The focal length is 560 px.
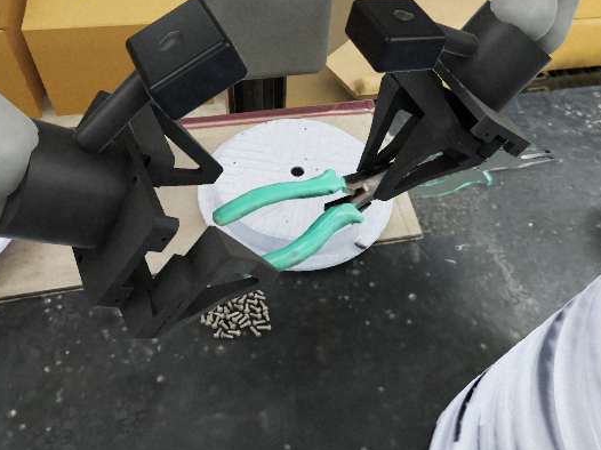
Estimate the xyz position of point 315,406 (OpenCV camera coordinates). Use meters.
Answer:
(0.011, 0.129, 0.395)

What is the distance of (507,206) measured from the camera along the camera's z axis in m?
0.515

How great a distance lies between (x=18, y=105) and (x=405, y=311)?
5.954ft

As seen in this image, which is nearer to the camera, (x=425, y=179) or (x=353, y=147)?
(x=425, y=179)

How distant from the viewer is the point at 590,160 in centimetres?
55.6

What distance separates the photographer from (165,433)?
38.0 cm

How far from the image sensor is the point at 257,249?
0.462m

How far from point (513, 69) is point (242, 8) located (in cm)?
43.5

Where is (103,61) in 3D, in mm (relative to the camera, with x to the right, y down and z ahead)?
(-630, -525, 1798)

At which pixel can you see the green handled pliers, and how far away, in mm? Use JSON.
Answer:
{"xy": [320, 227], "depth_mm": 384}

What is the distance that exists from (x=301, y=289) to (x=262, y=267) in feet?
0.475

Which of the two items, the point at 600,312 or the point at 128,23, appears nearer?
the point at 600,312

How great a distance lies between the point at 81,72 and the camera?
181.9cm

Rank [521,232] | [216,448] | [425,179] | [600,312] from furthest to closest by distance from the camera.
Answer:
1. [521,232]
2. [425,179]
3. [216,448]
4. [600,312]

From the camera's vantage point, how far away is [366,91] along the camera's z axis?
1774mm

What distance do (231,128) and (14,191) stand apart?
12.82 inches

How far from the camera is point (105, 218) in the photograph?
265 mm

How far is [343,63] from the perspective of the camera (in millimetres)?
1871
